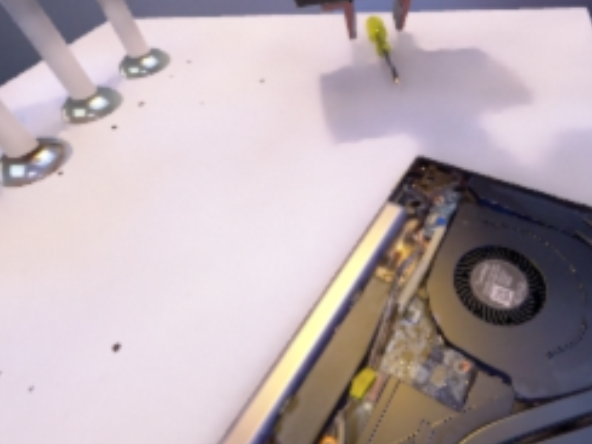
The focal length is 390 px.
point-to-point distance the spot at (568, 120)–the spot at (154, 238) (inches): 11
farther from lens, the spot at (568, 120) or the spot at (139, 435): spot at (568, 120)
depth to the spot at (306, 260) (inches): 9
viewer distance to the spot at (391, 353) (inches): 7
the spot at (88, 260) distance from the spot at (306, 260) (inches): 5
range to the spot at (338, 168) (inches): 11
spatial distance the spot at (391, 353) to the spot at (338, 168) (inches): 5
